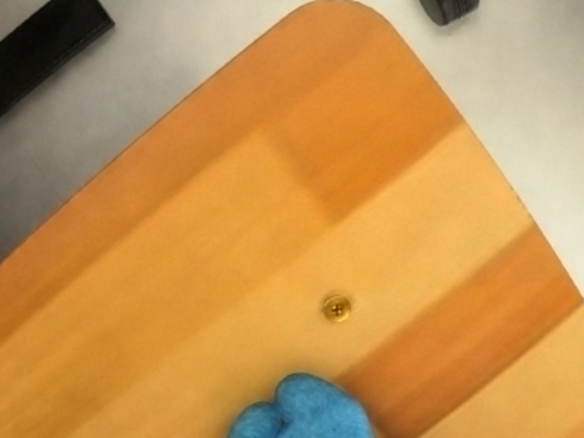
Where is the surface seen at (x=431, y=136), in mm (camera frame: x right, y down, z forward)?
(34, -20, 147)

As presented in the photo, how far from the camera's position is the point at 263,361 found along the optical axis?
153 mm

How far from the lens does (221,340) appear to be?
15.2cm

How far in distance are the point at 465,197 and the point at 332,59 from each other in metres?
0.047

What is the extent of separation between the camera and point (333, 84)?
14.4 cm

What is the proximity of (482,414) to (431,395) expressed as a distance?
0.66 inches

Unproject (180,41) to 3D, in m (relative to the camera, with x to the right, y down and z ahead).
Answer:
(-0.129, -0.208, 0.698)

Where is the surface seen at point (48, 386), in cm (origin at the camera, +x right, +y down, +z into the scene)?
(-6.4, 4.4, 15.1)

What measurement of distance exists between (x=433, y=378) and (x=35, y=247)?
10.7 cm

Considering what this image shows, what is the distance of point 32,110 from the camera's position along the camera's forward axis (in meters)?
0.699

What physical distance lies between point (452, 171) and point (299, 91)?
0.042 meters

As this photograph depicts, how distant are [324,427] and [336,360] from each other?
0.018m

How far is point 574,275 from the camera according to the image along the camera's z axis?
0.768m

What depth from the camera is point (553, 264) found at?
15.3 centimetres

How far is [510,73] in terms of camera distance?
724mm

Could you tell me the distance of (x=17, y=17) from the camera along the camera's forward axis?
0.681m

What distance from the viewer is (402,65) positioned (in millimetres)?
144
